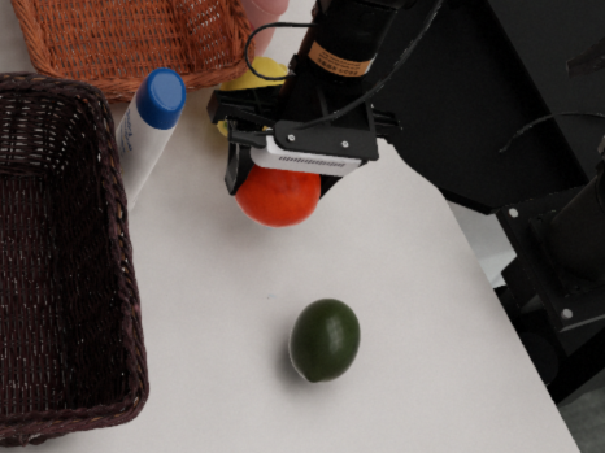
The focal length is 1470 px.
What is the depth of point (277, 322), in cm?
125.7
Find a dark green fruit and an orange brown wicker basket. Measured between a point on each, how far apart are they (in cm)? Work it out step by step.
Dark green fruit: pixel (331, 323), depth: about 120.0 cm
Orange brown wicker basket: pixel (37, 52), depth: about 122.2 cm
Difference in the image plane: about 33.1 cm
Depth difference = 122.2 - 120.0 = 2.2 cm
Straight-line distance = sqrt(difference in the image plane^2 + depth difference^2) = sqrt(33.1^2 + 2.2^2) = 33.2 cm
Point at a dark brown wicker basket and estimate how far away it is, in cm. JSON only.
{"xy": [120, 340], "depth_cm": 111.0}
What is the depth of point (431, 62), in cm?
148.4
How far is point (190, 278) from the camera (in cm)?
124.9
